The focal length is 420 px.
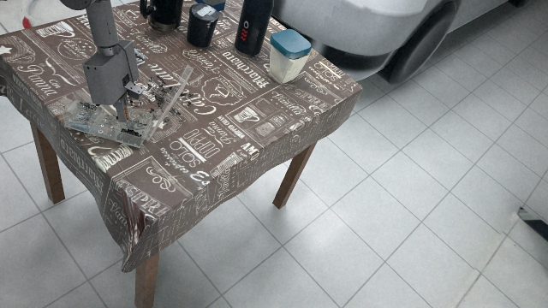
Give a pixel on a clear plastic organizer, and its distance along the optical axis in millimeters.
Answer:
(100, 114), 959 millimeters

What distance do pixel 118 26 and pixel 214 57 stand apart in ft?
0.97

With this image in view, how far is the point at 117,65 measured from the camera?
0.83 m

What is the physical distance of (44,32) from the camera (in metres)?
1.14

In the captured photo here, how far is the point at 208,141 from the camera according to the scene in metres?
1.04

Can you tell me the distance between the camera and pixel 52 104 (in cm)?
98.6

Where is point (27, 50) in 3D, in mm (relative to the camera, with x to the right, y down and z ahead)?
(-638, -267, 1078)

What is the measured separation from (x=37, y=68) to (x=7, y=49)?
100 millimetres

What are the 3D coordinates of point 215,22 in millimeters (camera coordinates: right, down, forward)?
(-171, -384, 1215)

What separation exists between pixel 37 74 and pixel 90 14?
36.9cm

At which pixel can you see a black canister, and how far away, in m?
[203, 33], 1.228 m

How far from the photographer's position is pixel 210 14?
1222mm

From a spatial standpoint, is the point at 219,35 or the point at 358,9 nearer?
the point at 219,35

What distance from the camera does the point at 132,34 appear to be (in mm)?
1230

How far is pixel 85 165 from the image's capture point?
96.9cm

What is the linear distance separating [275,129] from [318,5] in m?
1.15

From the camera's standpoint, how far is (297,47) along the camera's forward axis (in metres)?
1.18

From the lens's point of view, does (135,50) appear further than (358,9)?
No

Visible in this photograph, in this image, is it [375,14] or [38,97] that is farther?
[375,14]
